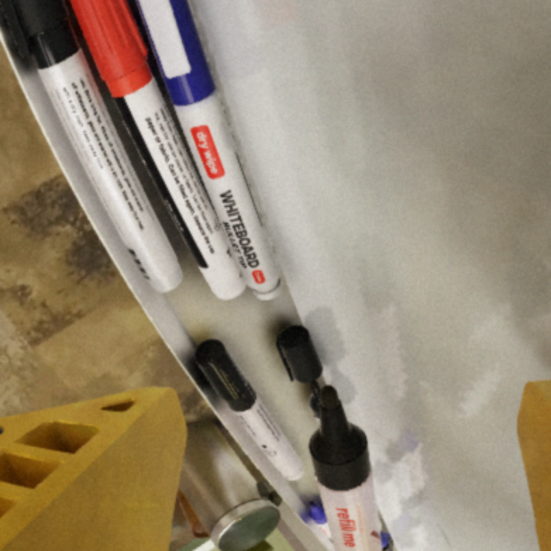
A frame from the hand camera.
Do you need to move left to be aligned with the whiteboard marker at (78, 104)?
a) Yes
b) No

a)

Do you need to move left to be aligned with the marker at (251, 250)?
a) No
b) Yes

b)

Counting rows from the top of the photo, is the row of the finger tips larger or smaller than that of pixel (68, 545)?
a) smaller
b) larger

a)

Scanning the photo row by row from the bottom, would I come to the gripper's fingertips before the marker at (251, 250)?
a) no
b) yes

b)

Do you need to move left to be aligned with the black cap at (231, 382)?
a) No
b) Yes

b)

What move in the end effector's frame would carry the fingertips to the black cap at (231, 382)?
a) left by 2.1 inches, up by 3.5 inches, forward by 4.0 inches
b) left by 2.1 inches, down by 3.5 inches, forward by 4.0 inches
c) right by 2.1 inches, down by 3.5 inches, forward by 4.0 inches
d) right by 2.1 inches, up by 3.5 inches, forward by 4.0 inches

b)

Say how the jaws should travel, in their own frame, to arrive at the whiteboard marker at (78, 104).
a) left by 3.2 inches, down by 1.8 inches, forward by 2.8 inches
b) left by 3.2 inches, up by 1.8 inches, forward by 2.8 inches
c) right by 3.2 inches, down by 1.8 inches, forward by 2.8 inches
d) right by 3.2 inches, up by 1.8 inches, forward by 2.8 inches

b)

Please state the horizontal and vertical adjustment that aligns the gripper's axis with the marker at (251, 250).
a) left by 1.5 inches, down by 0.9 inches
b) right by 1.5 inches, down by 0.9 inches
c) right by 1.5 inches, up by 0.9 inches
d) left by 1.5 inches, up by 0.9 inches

a)

